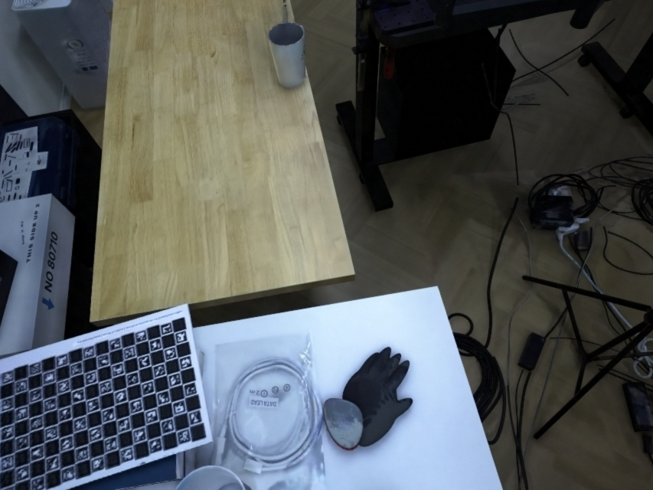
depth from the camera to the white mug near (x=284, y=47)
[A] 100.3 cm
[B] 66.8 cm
A

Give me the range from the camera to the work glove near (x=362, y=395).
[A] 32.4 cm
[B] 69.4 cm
B

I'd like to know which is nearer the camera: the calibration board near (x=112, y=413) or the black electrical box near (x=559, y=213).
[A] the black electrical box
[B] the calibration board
B

